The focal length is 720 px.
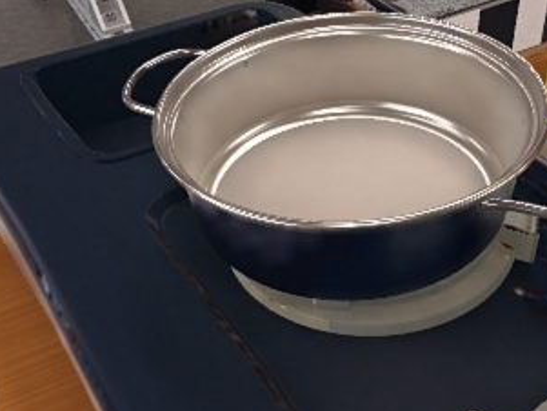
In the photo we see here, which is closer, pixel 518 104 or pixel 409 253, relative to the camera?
pixel 409 253

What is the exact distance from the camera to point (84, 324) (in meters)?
0.19

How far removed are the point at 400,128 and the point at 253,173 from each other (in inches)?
1.96

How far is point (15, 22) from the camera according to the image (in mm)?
540

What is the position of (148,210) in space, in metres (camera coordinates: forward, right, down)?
(0.225, -0.039, 0.002)

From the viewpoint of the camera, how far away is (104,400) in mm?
173

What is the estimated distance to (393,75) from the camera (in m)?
0.23

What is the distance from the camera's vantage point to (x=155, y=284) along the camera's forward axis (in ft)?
0.65

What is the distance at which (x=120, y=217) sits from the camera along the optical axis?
0.731 ft

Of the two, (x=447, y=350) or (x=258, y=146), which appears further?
(x=258, y=146)

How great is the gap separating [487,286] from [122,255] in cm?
10.2

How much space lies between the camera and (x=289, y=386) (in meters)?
0.17

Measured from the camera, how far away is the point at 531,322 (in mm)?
181

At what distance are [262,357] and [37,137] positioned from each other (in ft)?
0.43

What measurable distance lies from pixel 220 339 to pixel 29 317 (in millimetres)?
103

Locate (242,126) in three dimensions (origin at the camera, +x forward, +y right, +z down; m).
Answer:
(0.228, -0.010, -0.025)

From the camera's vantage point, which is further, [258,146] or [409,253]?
[258,146]
